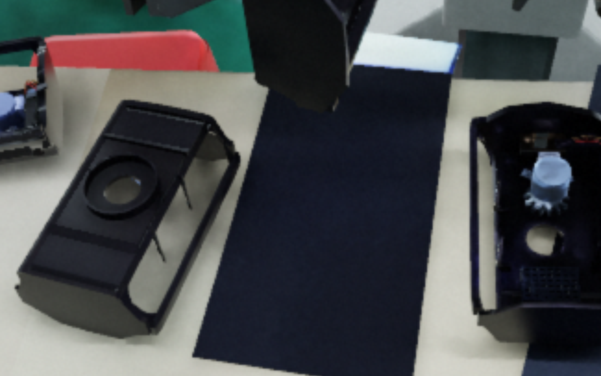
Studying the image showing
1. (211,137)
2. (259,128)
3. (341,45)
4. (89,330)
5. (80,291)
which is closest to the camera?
(341,45)

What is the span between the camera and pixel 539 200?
0.678m

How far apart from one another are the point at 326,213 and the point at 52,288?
226mm

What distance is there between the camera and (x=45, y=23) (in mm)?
1998

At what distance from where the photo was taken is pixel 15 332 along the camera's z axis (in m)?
0.670

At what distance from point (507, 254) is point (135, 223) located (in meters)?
0.288

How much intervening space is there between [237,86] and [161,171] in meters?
0.167

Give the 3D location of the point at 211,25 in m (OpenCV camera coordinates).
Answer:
(-0.201, -0.369, 1.951)

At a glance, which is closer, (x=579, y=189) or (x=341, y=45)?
(x=341, y=45)

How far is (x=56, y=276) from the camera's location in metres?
0.622

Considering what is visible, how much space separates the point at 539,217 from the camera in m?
0.681

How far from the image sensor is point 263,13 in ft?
1.617

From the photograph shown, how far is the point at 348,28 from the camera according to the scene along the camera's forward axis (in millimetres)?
589

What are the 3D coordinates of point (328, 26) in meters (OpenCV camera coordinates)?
(0.016, -0.090, 0.480)

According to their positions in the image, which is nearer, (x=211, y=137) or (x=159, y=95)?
(x=211, y=137)

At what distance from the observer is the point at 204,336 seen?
2.138ft

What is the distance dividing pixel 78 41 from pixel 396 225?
74.9 centimetres

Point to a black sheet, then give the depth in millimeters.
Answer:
[370,173], 734 millimeters
